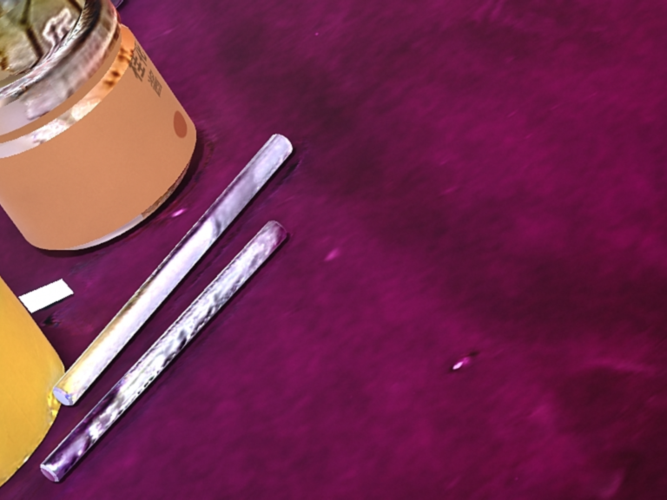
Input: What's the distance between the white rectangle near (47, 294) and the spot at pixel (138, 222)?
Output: 5 centimeters.
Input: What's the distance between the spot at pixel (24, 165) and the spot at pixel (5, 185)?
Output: 2 centimeters.
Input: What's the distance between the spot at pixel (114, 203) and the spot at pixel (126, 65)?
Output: 6 centimeters.
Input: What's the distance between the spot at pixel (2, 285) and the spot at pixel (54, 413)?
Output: 5 centimeters.
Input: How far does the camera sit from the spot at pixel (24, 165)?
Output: 124 centimeters.
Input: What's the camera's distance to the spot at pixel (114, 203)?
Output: 125 centimeters.
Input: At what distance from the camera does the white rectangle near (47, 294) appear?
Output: 126 centimeters.
